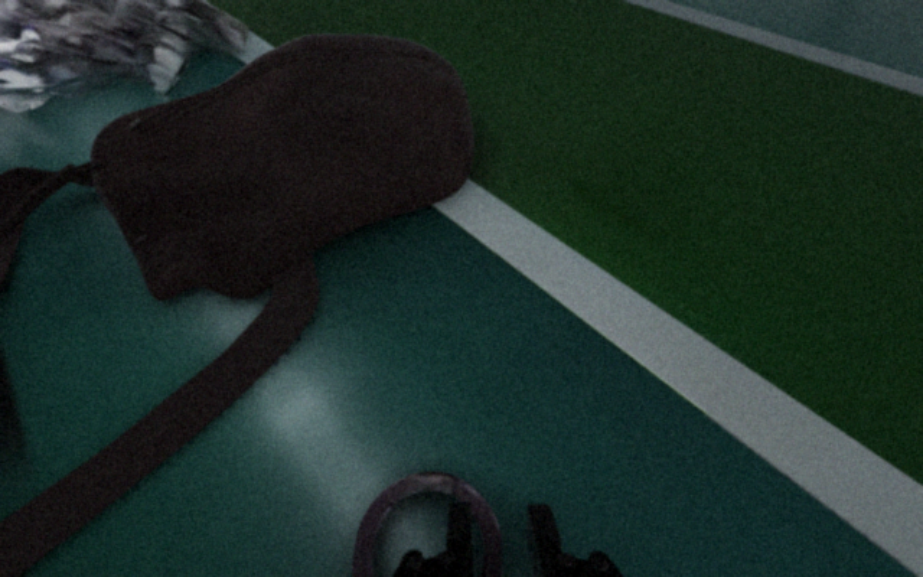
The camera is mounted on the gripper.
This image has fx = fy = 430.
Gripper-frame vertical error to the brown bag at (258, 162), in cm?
Up: 14.1 cm

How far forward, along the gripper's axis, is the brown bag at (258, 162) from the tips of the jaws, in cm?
11.4 cm

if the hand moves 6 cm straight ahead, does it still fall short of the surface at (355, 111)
Yes

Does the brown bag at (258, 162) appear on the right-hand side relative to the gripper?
No

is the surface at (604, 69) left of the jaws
No

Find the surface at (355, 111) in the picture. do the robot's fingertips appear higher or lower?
Lower

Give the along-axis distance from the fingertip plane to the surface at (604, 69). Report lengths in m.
0.324 m

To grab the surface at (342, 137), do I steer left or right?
Left

